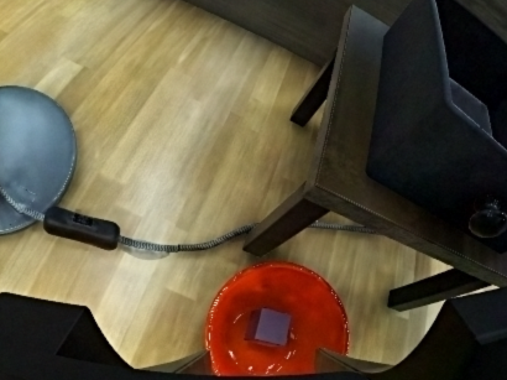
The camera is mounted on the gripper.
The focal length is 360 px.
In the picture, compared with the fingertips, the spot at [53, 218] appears higher.
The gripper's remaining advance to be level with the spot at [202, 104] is 0.259 m.
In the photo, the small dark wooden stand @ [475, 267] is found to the right of the gripper.
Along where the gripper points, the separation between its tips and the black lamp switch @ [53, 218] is 0.102 m.
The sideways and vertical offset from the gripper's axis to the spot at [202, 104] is 0.059 m to the left and 0.062 m up.
